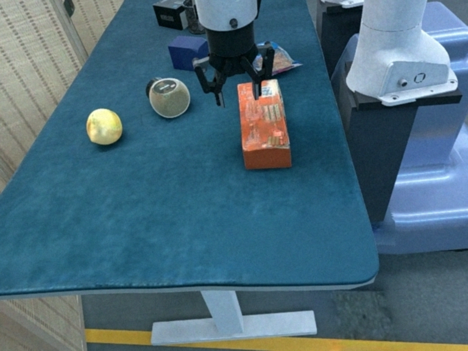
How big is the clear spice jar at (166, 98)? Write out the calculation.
Real span: about 9.2 cm
Opposite edges: (149, 98), (189, 98)
Span in pixels = 189 - 149 = 40 px
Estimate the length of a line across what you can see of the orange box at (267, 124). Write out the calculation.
Real span: about 8.7 cm
Opposite edges: (241, 128), (286, 122)
Span in pixels = sqrt((286 - 241)^2 + (128 - 122)^2) = 45 px
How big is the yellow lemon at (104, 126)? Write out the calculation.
Real span: about 7.5 cm
Opposite edges: (104, 109), (104, 144)
Span in pixels = 144 - 109 = 35 px
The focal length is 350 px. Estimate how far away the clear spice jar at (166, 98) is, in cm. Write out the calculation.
Depth = focal length * real span / span in pixels = 350 * 9.2 / 40 = 80.5 cm
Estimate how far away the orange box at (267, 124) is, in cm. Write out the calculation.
Depth = focal length * real span / span in pixels = 350 * 8.7 / 45 = 67.7 cm
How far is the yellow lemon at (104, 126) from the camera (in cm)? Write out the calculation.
Depth = focal length * real span / span in pixels = 350 * 7.5 / 35 = 75.0 cm
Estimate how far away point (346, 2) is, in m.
1.069
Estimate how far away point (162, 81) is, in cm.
80.5
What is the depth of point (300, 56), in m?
0.930
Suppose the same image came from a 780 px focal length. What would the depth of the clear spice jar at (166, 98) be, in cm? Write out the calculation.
Depth = focal length * real span / span in pixels = 780 * 9.2 / 40 = 179.4 cm
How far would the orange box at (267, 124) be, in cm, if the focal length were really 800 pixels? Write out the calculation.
Depth = focal length * real span / span in pixels = 800 * 8.7 / 45 = 154.7 cm
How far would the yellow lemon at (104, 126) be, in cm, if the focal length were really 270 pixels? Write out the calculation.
Depth = focal length * real span / span in pixels = 270 * 7.5 / 35 = 57.9 cm
